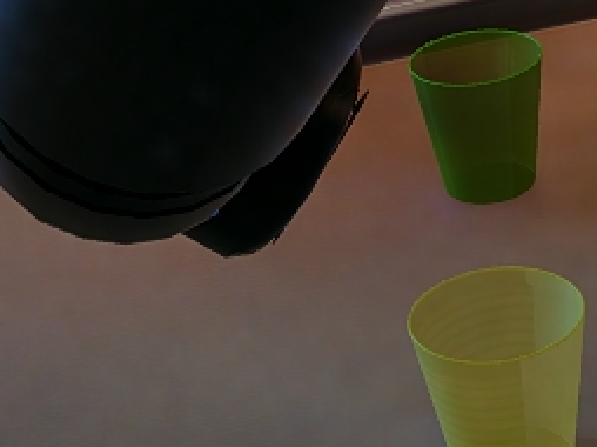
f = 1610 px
### Measure the width of the green plastic cup at (x=485, y=69) from the image.
1) 66 millimetres 2) 144 millimetres 3) 30 millimetres 4) 14 millimetres
1)

### The yellow plastic cup at (x=520, y=379) — depth?
1) 667 millimetres 2) 333 millimetres
1)

### the depth at the green plastic cup at (x=485, y=69)?
1) 473 millimetres 2) 1933 millimetres 3) 957 millimetres
3)

### What size is the green plastic cup at (x=485, y=69) along its longest edge?
1) 104 millimetres 2) 166 millimetres 3) 40 millimetres 4) 65 millimetres
1)

